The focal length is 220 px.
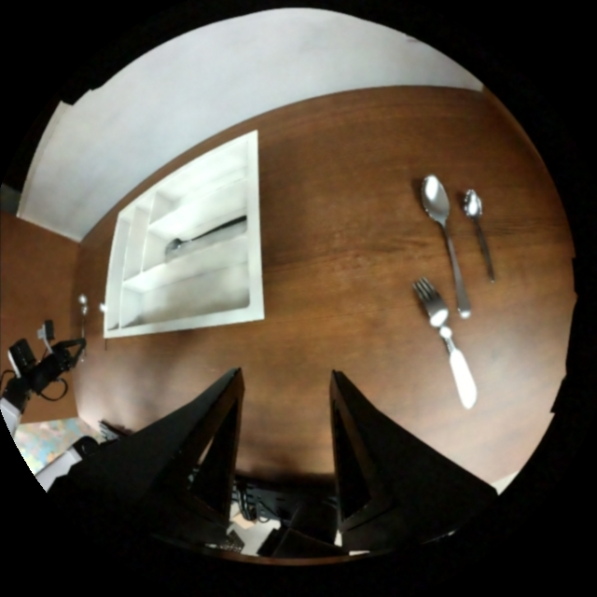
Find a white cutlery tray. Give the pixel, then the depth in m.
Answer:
(221, 288), 0.329 m

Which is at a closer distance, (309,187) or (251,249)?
(251,249)

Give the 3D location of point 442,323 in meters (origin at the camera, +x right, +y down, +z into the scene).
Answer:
(0.171, 0.029, 0.220)

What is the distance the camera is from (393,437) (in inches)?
1.68

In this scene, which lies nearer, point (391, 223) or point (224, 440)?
point (224, 440)

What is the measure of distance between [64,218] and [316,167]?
98.9 cm

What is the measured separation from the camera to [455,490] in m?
0.022

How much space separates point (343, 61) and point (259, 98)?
20.6 cm

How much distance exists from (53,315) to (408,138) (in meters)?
1.287

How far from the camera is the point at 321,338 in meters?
0.275

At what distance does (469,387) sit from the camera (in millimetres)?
202

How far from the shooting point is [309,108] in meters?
0.349

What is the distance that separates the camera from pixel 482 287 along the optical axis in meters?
0.219

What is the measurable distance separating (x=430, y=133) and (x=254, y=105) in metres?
0.384

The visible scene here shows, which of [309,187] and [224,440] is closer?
[224,440]

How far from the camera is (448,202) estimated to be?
23.7 centimetres

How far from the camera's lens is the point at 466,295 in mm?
223

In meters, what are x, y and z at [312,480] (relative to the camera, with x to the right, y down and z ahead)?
(0.021, 0.267, 0.243)
